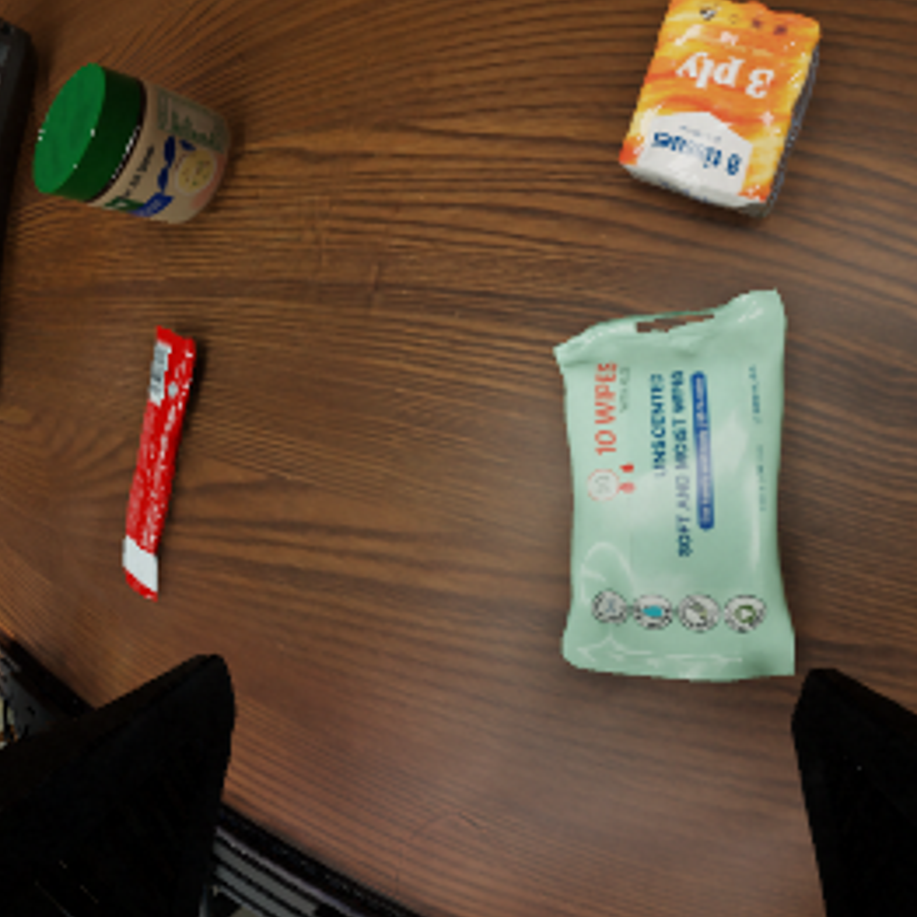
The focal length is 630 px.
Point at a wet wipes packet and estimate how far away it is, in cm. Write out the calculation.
Position in the image: (673, 474)
Edges: (574, 490), (776, 483)
Apparent span = √((776 − 574)² + (490 − 483)²) = 202 px
Real span ≈ 6.4 cm
Depth = focal length × real span / apparent span = 630 × 6.4 / 202 = 20.0 cm
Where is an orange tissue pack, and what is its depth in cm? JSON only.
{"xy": [729, 75], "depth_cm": 15.2}
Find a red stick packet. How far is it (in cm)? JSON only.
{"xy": [166, 421], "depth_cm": 28.4}
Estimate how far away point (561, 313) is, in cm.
21.1
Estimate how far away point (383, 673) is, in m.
0.27
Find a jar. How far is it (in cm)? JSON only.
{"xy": [190, 173], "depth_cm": 23.9}
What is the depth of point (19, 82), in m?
0.31
